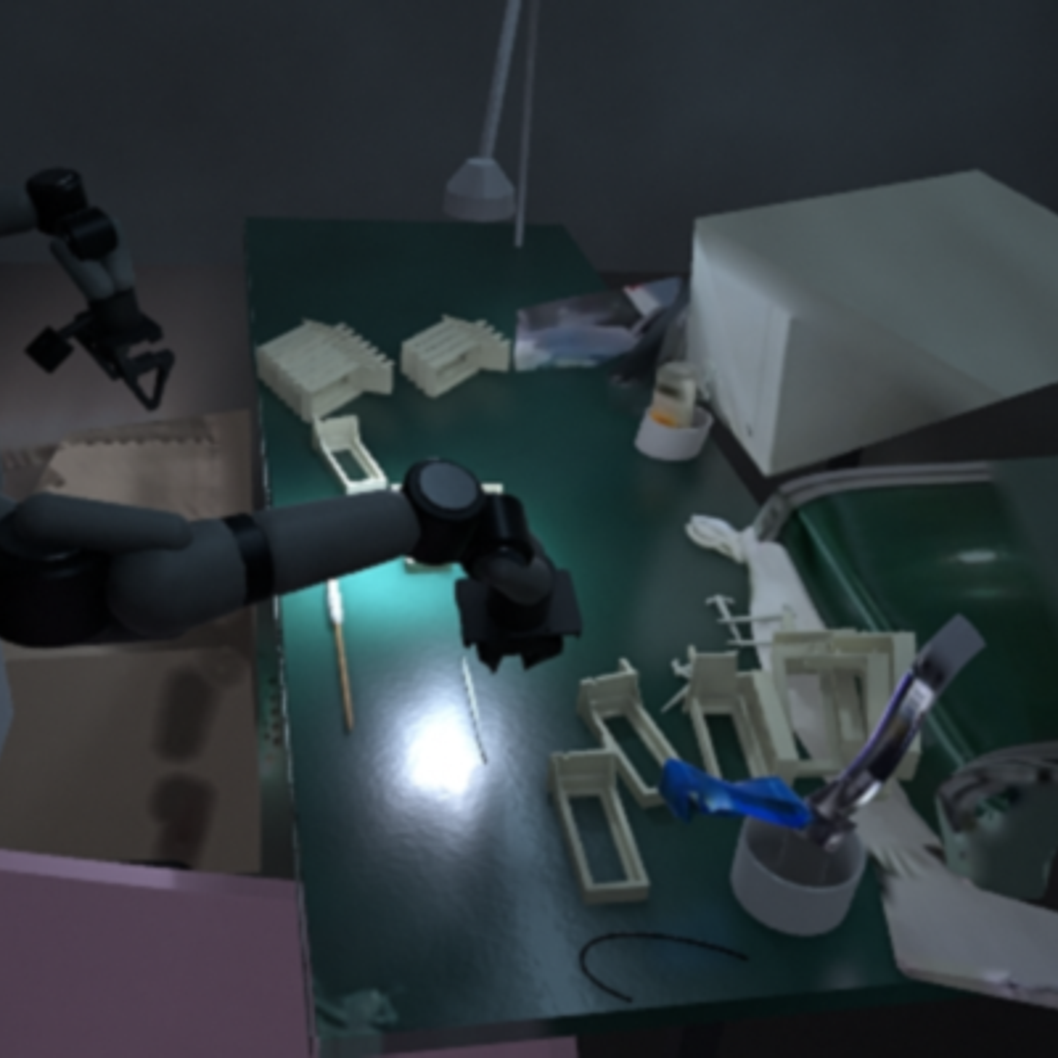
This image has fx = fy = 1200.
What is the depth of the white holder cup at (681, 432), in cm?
156.0
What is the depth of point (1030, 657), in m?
1.085
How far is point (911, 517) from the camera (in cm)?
127.7
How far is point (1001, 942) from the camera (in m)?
0.919
